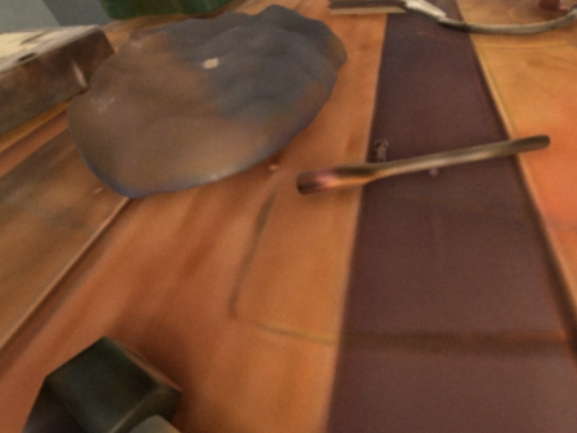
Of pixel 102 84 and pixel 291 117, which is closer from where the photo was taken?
pixel 291 117

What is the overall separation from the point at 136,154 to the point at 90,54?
0.156 m

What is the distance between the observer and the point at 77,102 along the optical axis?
4.62 inches

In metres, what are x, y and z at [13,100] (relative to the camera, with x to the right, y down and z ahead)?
(-0.166, -0.073, 0.170)

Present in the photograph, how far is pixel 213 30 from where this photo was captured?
0.149m

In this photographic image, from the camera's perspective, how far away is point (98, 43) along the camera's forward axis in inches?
7.61

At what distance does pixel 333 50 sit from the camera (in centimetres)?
13.8

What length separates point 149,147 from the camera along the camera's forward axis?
10.0 cm

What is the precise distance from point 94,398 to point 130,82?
0.116 m

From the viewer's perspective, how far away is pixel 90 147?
4.50 inches

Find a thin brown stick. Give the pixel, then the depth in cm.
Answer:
(354, 177), 8.4 cm

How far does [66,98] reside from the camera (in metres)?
0.190

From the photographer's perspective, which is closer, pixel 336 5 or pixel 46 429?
pixel 46 429

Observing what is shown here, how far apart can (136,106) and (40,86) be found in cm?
13.1

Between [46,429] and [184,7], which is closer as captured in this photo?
[46,429]

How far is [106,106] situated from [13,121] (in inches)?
4.41

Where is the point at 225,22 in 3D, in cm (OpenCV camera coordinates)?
(-3.5, -11.5, 15.0)

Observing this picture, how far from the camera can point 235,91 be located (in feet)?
0.359
